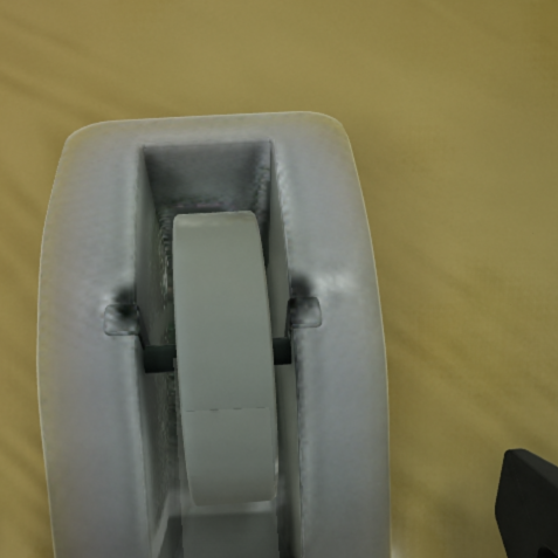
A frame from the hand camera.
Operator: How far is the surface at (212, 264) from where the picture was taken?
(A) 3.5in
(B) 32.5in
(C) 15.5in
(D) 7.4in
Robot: A
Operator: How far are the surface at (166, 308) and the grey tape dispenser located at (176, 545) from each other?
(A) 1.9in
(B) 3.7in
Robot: A
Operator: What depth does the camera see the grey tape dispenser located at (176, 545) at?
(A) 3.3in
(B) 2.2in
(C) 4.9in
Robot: C
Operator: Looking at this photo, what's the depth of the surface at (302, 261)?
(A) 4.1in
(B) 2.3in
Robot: A
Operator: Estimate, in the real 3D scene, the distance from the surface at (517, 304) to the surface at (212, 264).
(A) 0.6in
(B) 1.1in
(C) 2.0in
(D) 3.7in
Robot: D
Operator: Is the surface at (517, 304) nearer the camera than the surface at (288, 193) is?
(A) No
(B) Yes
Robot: A
